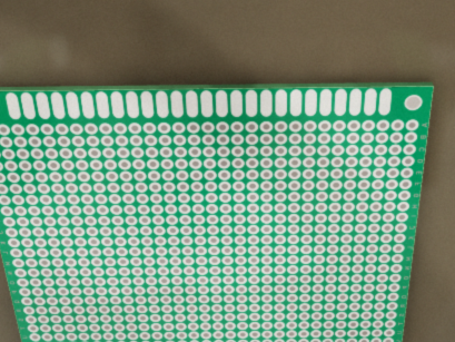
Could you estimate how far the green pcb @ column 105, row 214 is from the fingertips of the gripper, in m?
Roughly 0.024 meters.
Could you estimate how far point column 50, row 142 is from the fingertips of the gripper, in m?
Roughly 0.037 meters.
